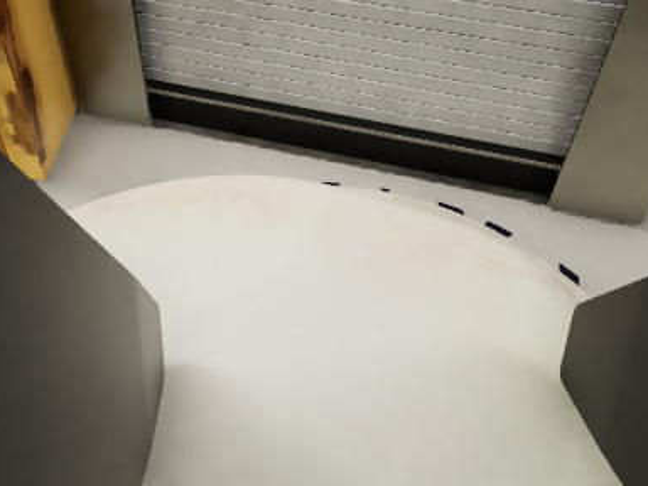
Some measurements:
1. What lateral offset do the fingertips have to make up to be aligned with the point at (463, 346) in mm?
Roughly 15 millimeters right.
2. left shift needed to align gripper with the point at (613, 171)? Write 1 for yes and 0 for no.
0
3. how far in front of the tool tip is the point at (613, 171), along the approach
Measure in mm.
67 millimeters.
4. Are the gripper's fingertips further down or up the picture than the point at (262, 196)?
In the picture, the gripper's fingertips appear further down.
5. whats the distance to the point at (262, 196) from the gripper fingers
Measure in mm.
35 millimeters, roughly.
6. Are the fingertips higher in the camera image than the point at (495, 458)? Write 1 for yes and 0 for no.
1.
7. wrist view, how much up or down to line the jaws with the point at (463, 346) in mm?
It's 6 millimeters down.
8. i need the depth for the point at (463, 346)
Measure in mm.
104 millimeters, roughly.
